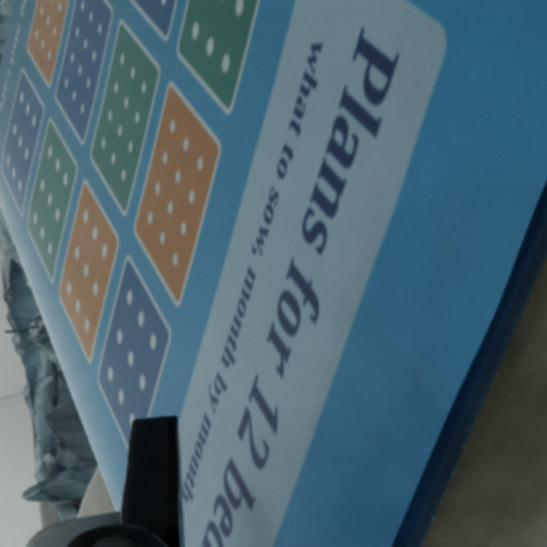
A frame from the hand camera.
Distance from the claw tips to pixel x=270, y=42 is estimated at 6.8 cm.
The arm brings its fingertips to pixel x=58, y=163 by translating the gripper 6.1 cm to the left, 3.2 cm up and 11.2 cm forward.
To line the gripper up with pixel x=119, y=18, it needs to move 4.3 cm to the left.
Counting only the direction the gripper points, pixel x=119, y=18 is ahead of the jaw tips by 8.3 cm.
